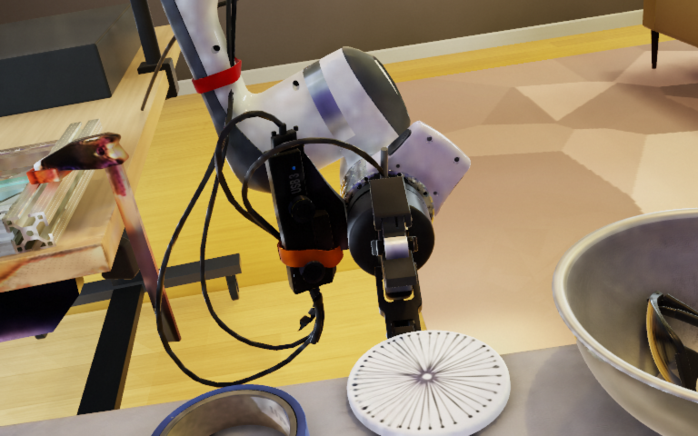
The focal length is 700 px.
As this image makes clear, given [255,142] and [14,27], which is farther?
[14,27]

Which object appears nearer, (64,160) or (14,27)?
(64,160)

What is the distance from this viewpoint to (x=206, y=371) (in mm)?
1756

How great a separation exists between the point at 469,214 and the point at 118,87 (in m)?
1.375

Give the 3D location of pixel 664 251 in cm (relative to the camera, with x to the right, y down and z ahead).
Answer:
(21.0, 2.2, 46.3)

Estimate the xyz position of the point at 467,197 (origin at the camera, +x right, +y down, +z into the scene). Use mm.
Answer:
(413, -71, 2428)

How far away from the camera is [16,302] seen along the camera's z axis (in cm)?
67.6

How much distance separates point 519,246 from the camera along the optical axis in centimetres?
208.1

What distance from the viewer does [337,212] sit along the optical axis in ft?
2.097

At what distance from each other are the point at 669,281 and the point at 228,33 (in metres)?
0.447

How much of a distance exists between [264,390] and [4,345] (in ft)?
5.988

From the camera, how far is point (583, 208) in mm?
2241

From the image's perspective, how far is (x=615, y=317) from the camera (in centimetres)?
44.9

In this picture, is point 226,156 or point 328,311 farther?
point 328,311

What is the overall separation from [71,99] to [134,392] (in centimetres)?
85.0

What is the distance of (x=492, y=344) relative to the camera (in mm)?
1695

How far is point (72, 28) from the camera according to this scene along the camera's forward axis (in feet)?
4.242
